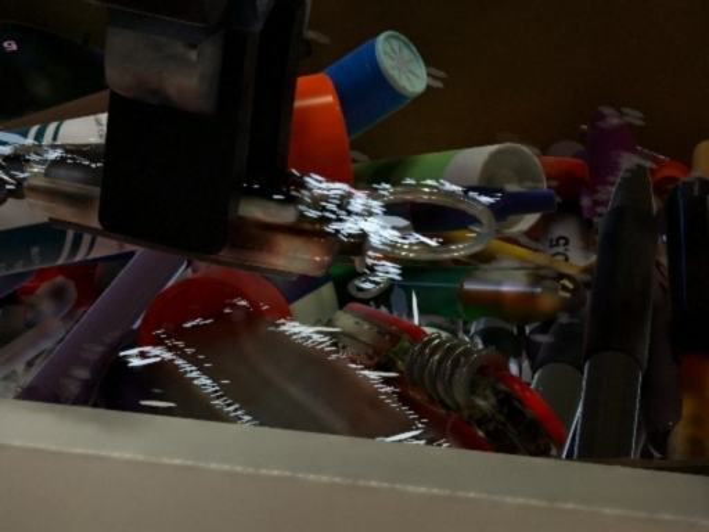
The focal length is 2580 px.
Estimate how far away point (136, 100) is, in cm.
40.7
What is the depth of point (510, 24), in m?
0.580
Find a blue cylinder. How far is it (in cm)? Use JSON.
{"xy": [363, 71], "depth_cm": 54.5}
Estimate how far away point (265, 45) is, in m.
0.421
